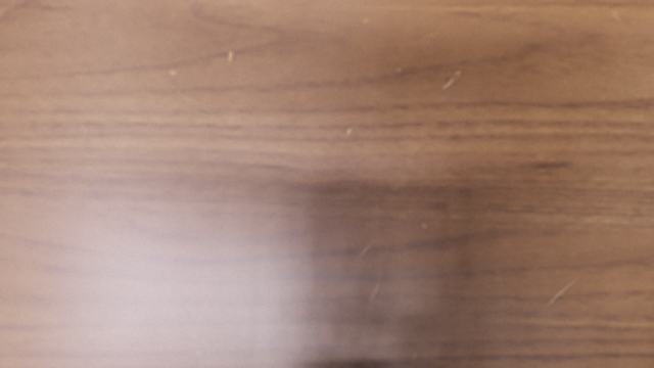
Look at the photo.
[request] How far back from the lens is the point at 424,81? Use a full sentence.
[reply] In camera coordinates, the point at 424,81 has a depth of 19.9 centimeters.
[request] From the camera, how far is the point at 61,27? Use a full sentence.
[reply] Relative to the camera, the point at 61,27 sits at a depth of 20.0 centimeters.
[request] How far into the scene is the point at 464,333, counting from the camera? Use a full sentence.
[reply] The point at 464,333 appears at a camera distance of 19.6 centimeters.
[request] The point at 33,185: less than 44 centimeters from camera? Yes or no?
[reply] yes
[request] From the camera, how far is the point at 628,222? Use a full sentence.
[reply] The distance between the lens and the point at 628,222 is 19.7 centimeters.
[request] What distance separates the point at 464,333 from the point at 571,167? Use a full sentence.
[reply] The vector from the point at 464,333 to the point at 571,167 has a length of 7.4 centimeters.
